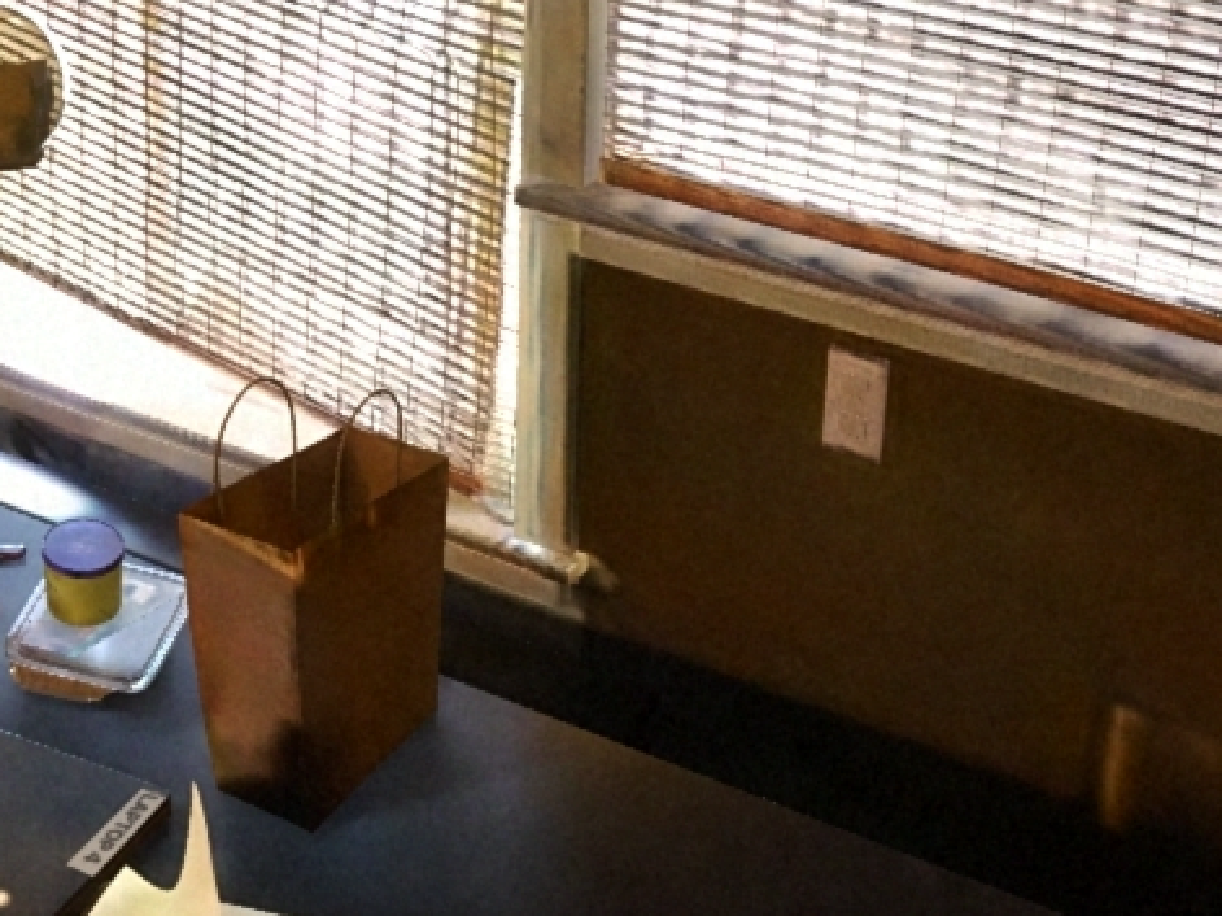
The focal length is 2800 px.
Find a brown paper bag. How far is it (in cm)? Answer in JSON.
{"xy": [351, 631], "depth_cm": 244.1}
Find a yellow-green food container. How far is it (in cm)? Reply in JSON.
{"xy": [92, 600], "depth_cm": 260.6}
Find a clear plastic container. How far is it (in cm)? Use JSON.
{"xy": [29, 642], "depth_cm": 259.9}
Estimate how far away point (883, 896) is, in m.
2.36
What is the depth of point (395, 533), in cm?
245.1
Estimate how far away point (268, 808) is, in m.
2.46
